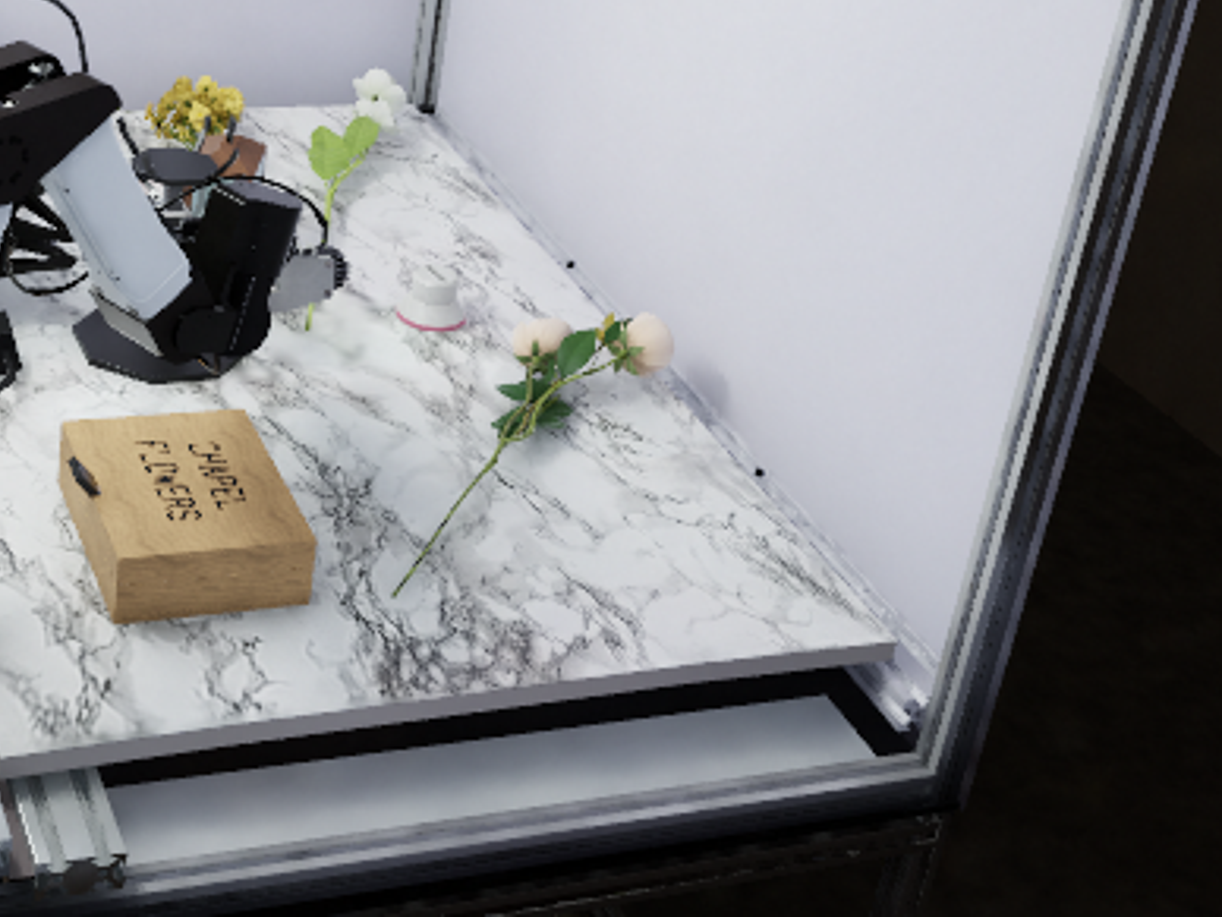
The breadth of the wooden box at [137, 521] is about 0.6ft.
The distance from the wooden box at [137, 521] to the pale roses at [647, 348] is 1.9ft.
